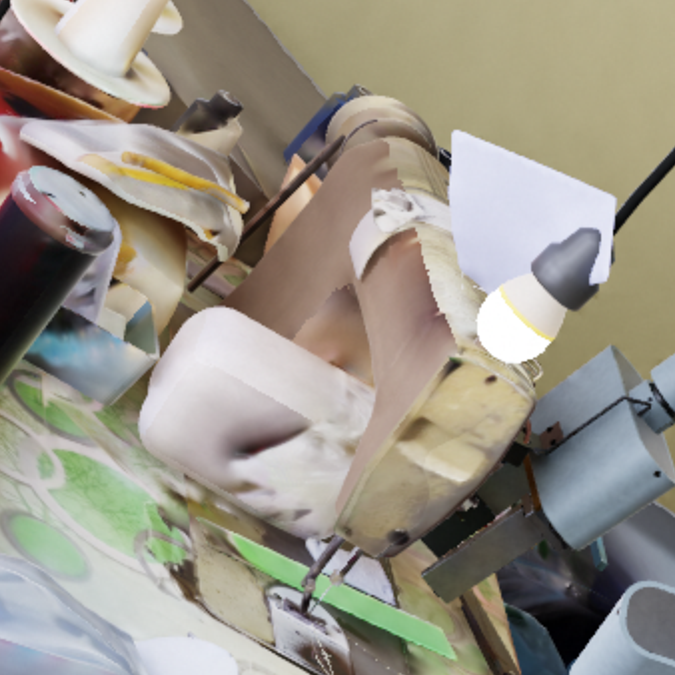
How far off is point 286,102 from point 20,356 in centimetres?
86.1

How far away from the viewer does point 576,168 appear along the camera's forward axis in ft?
12.081

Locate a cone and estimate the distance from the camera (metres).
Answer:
[94, 36], 2.533 metres

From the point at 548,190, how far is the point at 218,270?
68.9cm

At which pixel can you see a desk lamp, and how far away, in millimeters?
[518,238], 2417 millimeters

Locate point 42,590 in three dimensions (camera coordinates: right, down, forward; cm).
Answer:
(-16.9, 14.5, 221.6)

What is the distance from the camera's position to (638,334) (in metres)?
3.764

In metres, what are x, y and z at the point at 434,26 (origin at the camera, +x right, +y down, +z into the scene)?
(0.091, -0.292, 3.607)

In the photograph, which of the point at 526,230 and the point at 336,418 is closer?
the point at 526,230

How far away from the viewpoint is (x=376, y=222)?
2.667 meters

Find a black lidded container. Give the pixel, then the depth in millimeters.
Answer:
(60, 194), 2532 millimeters

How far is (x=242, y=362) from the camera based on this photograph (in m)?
2.627

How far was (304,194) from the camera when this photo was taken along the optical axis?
3.061 metres

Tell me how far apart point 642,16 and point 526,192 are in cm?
125.5

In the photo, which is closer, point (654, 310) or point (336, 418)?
point (336, 418)

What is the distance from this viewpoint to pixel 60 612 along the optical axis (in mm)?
2206

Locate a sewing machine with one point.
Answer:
(416,446)

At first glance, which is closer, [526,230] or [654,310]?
[526,230]

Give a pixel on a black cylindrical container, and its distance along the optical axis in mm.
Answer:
[10,278], 2524 mm

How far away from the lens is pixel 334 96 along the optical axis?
3.224m

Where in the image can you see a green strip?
(368, 606)

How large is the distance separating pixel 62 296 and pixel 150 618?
0.800 feet

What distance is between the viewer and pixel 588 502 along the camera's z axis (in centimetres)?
257.0
